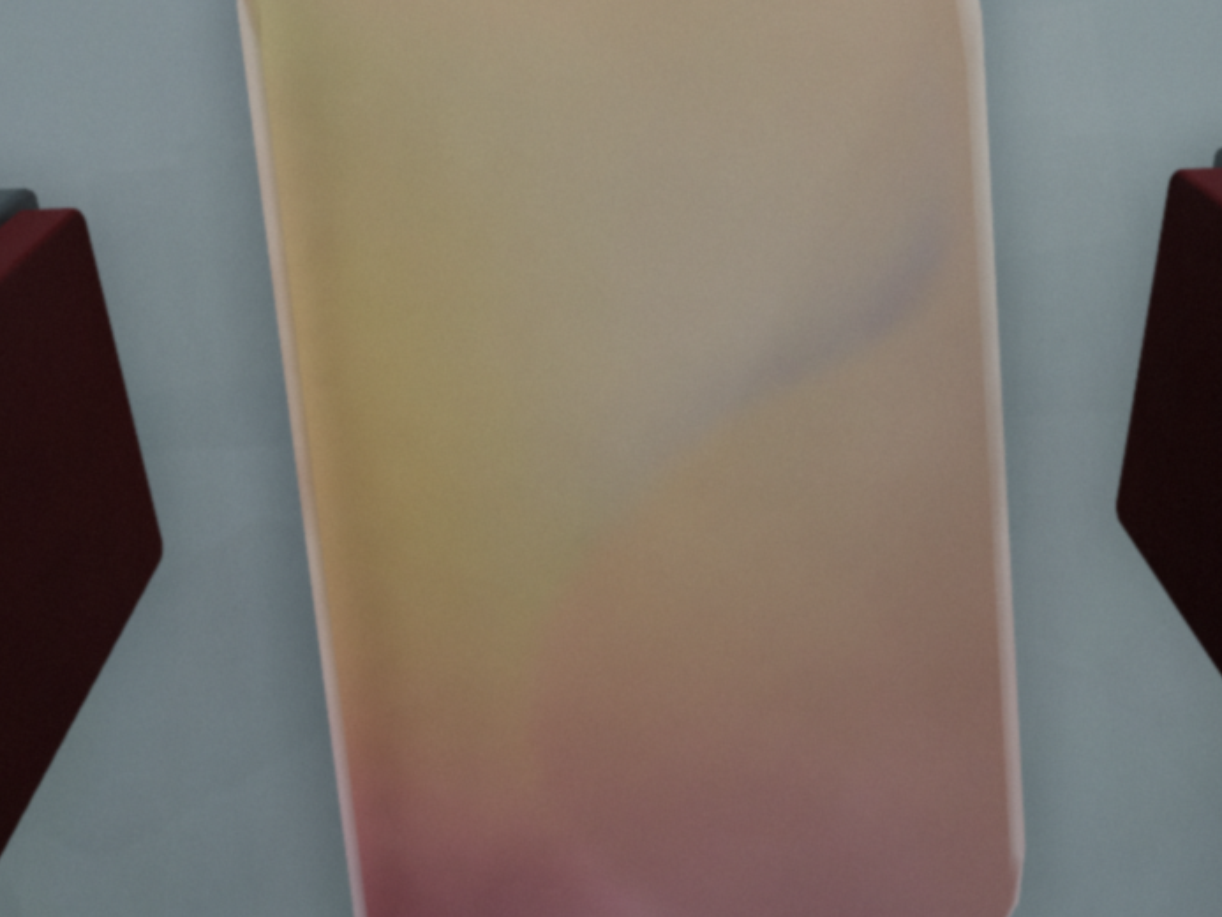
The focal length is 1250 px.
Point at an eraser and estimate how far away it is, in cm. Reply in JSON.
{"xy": [655, 103], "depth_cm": 6.4}
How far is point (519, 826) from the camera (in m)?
0.08
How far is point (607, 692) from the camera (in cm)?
7.4
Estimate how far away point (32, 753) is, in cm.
6.1
